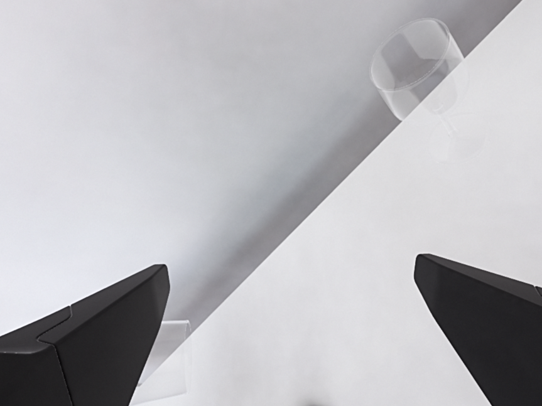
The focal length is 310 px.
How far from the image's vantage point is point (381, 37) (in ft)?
1.623

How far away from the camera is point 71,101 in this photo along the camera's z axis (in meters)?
0.387

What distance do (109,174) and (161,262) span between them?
0.774 ft

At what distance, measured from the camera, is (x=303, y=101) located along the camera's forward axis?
1.691ft

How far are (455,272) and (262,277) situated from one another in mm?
352

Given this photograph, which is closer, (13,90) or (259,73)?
(13,90)

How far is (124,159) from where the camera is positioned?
18.17 inches

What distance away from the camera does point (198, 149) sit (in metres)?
0.499

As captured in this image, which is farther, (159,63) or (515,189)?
(159,63)

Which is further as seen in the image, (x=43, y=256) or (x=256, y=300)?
(x=43, y=256)

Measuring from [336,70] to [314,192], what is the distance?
0.258m

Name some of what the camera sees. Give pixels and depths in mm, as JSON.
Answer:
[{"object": "clear wine glass", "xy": [441, 76], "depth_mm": 206}]

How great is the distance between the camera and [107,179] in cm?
47.2

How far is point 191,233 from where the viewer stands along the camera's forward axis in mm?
615

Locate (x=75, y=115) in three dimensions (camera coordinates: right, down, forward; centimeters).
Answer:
(-24.8, -11.1, 39.8)

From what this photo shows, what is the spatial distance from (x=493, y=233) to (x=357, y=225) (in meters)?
0.126

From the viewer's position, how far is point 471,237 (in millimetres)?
271

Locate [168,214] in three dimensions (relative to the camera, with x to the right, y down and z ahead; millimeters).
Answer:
(-185, 21, 561)
